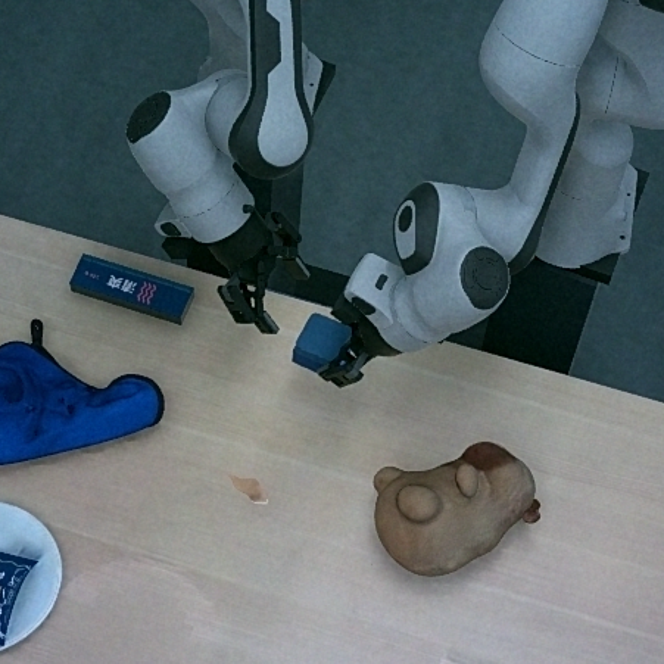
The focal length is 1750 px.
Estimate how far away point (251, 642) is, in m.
2.152
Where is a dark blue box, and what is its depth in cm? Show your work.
Pixel: (150, 299)
Edges: (75, 271), (189, 307)
Apparent span = √((189 - 75)² + (307 - 271)²) = 120 px
True span ≈ 16.5 cm
Distance from the camera = focal length × true span / apparent span = 1750 × 16.5 / 120 = 240.6 cm
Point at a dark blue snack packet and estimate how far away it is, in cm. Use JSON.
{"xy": [0, 591], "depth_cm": 212.9}
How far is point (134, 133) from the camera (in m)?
2.022
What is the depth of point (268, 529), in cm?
223.8
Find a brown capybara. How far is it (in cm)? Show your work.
Pixel: (439, 538)
Edges: (377, 531), (535, 488)
Apparent span = √((535 - 377)² + (531 - 488)²) = 164 px
True span ≈ 20.9 cm
Distance from the camera = focal length × true span / apparent span = 1750 × 20.9 / 164 = 223.0 cm
